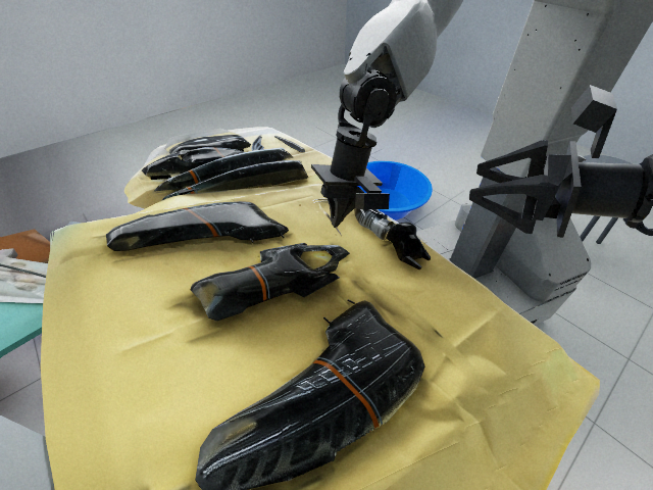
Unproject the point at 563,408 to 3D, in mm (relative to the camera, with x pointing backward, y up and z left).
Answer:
(-423, -214, -309)

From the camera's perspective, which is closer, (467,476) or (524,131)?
(467,476)

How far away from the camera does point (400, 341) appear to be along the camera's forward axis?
39.4cm

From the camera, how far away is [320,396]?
31.0cm

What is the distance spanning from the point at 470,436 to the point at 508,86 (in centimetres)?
86.3

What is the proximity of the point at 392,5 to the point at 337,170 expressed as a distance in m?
0.26

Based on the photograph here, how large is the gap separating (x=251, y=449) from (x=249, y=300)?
0.581ft

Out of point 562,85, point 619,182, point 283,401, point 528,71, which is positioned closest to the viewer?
point 283,401

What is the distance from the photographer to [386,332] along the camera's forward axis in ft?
1.32

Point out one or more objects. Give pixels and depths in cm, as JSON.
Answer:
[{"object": "long black hull", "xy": [288, 173], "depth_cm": 81.3}]

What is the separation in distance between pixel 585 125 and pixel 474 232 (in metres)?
0.87

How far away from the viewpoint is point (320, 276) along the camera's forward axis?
461 millimetres

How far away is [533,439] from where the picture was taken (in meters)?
0.38

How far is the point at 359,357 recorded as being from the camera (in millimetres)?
360

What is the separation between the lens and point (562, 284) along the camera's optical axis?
1.11 meters

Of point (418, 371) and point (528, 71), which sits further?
point (528, 71)

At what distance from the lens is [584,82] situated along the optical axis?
711 mm

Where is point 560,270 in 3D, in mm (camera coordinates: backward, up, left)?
(-1109, -86, -802)
